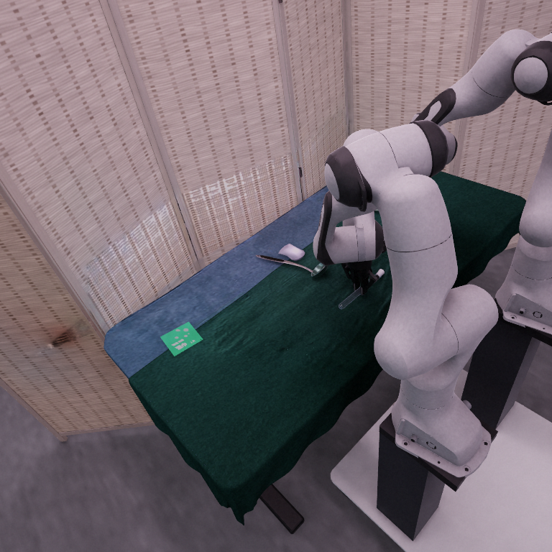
> Which is the far one, the spot at pixel (214, 304) or the spot at pixel (428, 65)? Answer in a sentence.
Between the spot at pixel (214, 304) and the spot at pixel (428, 65), the object deeper in the scene is the spot at pixel (428, 65).
> Say which is nearer to the lens: the green packet at (178, 342) or the spot at pixel (224, 452). Answer in a sentence.
Between the green packet at (178, 342) and the spot at pixel (224, 452), the lens is nearest to the spot at pixel (224, 452).
> need distance the spot at pixel (214, 304) to the green packet at (178, 342)
I need it in m. Answer in a sentence.
The spot at pixel (214, 304) and the green packet at (178, 342) sit about 0.18 m from each other.
> What depth does the camera see the spot at pixel (279, 362) at? I need it in m. Answer in a sentence.
Relative to the camera, the spot at pixel (279, 362) sits at a depth of 1.26 m.
> Quick one: depth of the spot at pixel (405, 321)? I need it in m. Answer in a sentence.
From the viewpoint of this photo, the spot at pixel (405, 321) is 0.76 m away.
> How far away does the spot at pixel (1, 288) sit from the point where this was shot? I need it in m. Answer in a sentence.
The spot at pixel (1, 288) has a depth from the camera of 1.33 m.
> depth from camera for the spot at pixel (222, 267)
I need it in m. Tell me briefly.
The spot at pixel (222, 267) sits 1.60 m from the camera.
